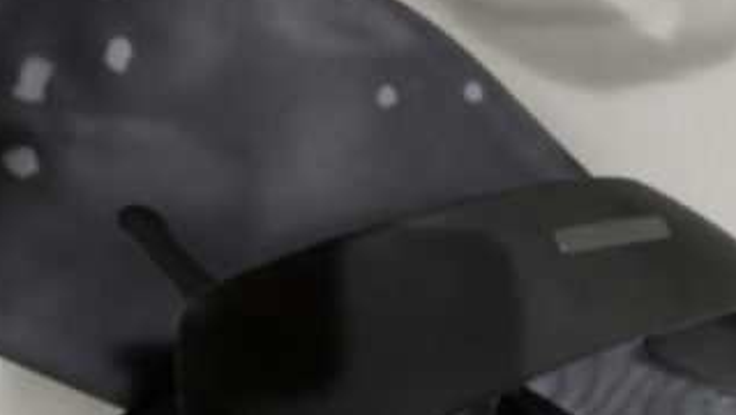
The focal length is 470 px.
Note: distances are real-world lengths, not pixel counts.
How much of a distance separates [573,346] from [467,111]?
53 mm

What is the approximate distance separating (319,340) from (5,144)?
0.068m

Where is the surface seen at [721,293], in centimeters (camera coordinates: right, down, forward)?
(5.4, 1.4, 7.3)

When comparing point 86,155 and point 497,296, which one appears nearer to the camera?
point 497,296

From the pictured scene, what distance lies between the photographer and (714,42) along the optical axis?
0.133 metres

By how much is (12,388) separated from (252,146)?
75 mm

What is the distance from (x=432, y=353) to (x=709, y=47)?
12.5 cm

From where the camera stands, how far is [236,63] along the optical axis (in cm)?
8.9

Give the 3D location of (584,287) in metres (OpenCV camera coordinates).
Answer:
(0.031, 0.012, 0.067)

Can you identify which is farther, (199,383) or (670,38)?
(670,38)

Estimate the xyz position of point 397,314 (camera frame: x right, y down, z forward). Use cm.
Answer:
(0.4, 1.5, 6.3)

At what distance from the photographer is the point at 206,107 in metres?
0.090

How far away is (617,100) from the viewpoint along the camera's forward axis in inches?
4.99

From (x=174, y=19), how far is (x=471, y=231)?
64 mm

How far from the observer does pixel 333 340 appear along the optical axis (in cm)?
6.2

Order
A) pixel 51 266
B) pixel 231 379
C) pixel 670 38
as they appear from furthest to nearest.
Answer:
pixel 670 38 → pixel 51 266 → pixel 231 379

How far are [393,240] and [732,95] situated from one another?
0.124 meters

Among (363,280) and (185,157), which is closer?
(363,280)

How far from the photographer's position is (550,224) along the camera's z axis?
0.230 feet

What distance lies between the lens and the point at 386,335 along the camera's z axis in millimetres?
62

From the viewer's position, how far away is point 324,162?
95 mm

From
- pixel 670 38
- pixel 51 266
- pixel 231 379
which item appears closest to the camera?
pixel 231 379

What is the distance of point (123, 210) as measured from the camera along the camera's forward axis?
0.085 m
